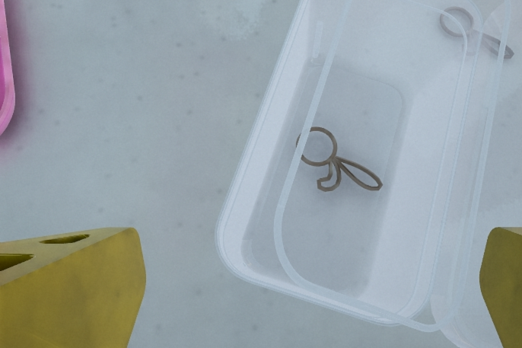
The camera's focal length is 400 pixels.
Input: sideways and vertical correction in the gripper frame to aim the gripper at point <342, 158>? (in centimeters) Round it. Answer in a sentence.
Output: In the gripper's frame, pointing the fingers straight at point <342, 158> calls for a shift of 2 centimeters to the right and 3 centimeters down.
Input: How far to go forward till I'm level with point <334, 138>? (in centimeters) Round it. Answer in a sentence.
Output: Depth-wise, along the approach, point <334, 138> lies in front of the fingers by 12 centimeters.
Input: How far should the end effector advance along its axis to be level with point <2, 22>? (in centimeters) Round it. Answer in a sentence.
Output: In the pointing direction, the distance still to close between the jaws and point <2, 22> is 14 centimeters.
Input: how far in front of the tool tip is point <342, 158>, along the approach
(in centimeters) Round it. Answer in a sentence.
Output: In the gripper's forward direction, the gap from the tips to point <342, 158> measures 11 centimeters.
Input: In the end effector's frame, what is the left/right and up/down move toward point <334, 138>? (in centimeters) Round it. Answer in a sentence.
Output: Aligning the claw with point <334, 138> in the gripper frame takes 2 centimeters to the right and 2 centimeters down.
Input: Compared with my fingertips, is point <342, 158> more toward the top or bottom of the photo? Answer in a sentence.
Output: Point <342, 158> is nearer the top of the photo than the fingertips.
